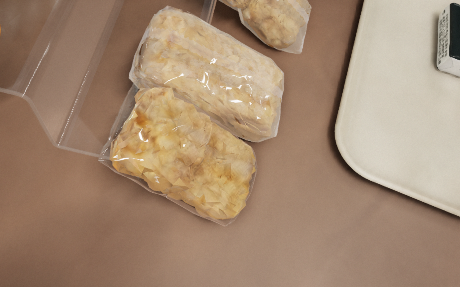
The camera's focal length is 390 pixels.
What's the camera depth reading for the wrapped snack at (210, 156) (millimeters)?

Approximately 250 mm

Give your best guess for how wide the wrapped snack at (210, 156) is. I need it in millimeters.

Approximately 62 mm

Need to know how long the wrapped snack at (210, 156) is before moving on. I need it in millimeters.

Approximately 105 mm

